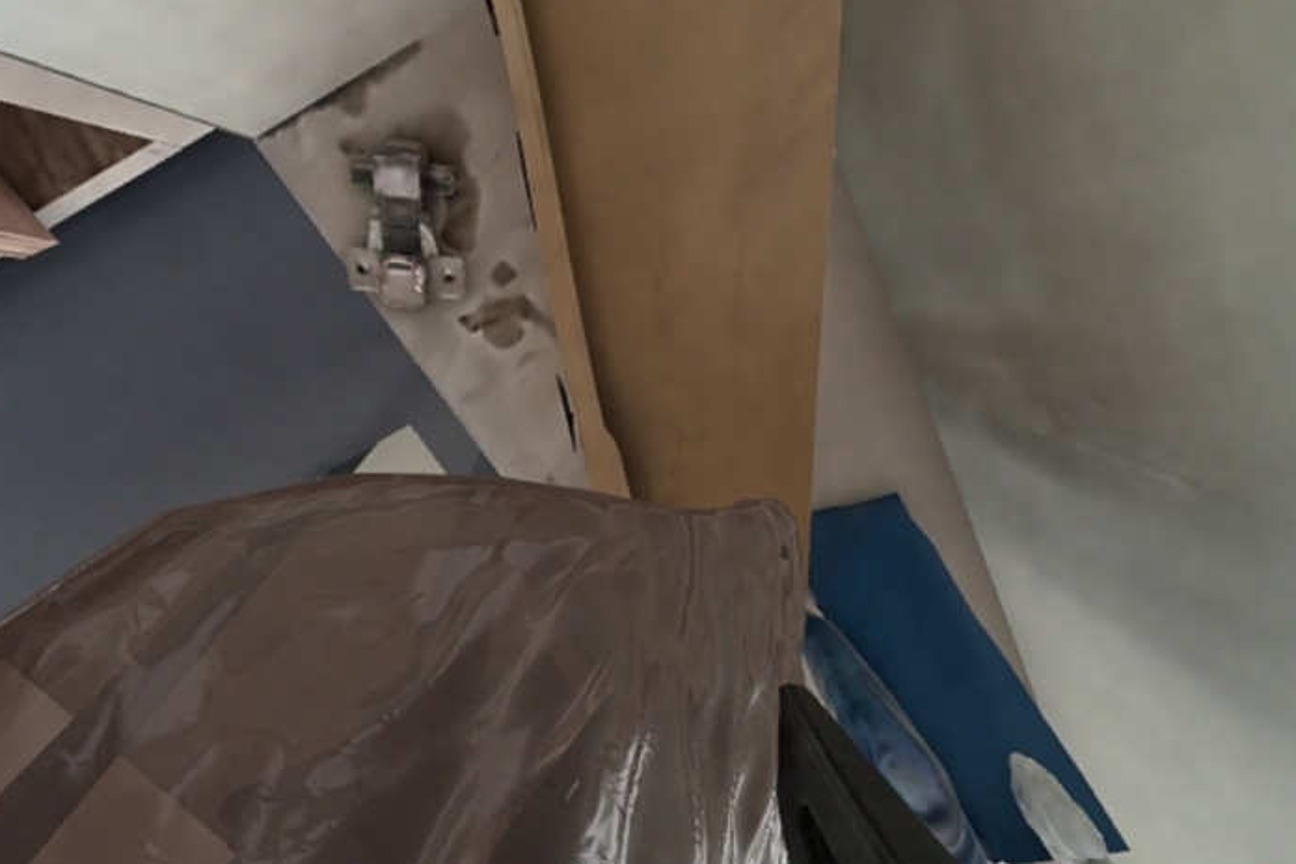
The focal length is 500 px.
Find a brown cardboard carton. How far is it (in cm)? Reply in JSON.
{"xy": [680, 287], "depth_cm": 15.9}
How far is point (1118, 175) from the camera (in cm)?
16.2
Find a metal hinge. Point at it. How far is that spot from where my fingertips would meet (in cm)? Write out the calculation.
Where the fingertips would meet: at (600, 705), depth ≈ 8.8 cm
Metal hinge: at (425, 278), depth ≈ 26.6 cm
Ahead = object depth - fingertip depth = 26.6 - 8.8 = 17.8 cm
Right of the fingertips ≈ -9.8 cm
Down from the fingertips ≈ -10.7 cm
Total distance = √(ahead² + right² + down²) = √(17.8² + (-9.8)² + (-10.7)²) = 23.0 cm
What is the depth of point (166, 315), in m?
0.889
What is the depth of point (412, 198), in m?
0.249
